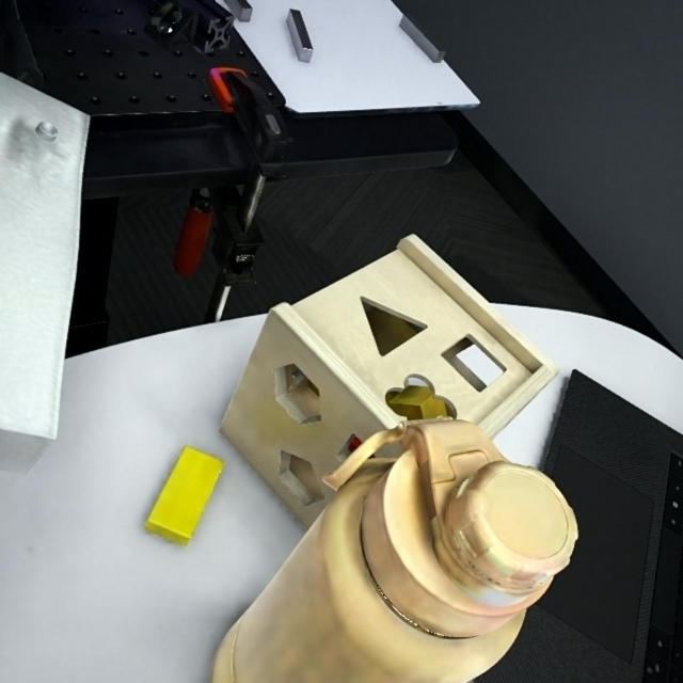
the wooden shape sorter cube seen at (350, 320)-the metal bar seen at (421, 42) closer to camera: The wooden shape sorter cube.
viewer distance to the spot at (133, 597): 0.426 m.
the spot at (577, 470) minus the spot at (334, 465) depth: 0.157 m.
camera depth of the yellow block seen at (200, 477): 0.471 m.
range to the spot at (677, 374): 0.748 m.
